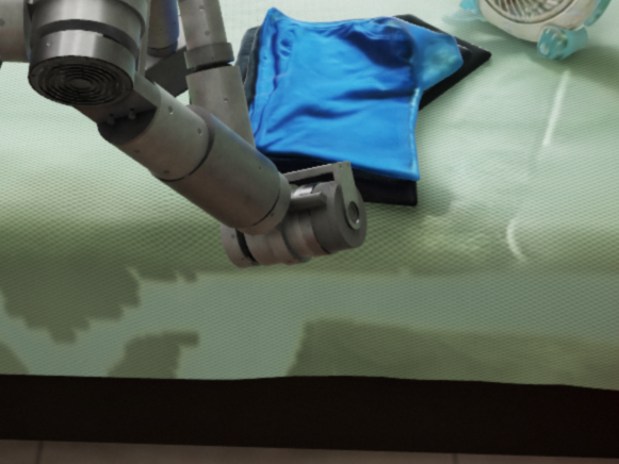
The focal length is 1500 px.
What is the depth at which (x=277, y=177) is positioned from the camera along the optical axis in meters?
1.52

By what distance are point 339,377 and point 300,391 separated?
6.0cm

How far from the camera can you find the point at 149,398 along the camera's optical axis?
210.4 centimetres

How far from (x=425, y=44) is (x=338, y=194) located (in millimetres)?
533

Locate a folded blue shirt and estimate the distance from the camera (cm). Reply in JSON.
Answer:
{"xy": [332, 81], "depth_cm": 197.5}

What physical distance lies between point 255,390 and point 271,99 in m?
0.42

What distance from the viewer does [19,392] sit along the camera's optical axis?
2096mm

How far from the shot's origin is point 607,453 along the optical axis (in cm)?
217.7

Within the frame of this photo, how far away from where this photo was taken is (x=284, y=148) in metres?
1.88

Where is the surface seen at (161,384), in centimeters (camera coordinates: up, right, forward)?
(-21.2, -20.6, 208.5)

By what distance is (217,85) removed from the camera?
1.60 meters

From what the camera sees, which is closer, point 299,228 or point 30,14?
point 30,14

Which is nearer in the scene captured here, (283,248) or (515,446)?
(283,248)

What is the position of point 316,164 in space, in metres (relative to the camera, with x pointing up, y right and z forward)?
(0.086, 0.009, 1.901)

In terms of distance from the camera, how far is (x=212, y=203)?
57.85 inches

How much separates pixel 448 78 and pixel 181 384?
563 millimetres

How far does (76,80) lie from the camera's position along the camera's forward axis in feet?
4.29

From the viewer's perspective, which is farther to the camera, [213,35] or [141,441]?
[141,441]
